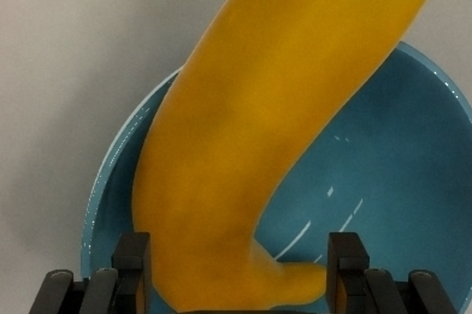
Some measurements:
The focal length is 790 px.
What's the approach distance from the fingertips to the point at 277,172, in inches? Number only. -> 0.8
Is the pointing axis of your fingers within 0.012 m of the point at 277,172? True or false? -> False
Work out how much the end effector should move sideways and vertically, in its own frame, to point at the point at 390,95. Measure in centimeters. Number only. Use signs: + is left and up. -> -5.6, 2.7
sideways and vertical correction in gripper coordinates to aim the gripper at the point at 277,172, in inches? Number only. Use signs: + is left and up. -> -0.4, 0.8
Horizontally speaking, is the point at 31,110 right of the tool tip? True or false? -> False
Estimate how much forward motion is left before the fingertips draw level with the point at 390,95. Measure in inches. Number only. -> 3.9
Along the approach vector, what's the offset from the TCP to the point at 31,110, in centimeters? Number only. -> 10.4
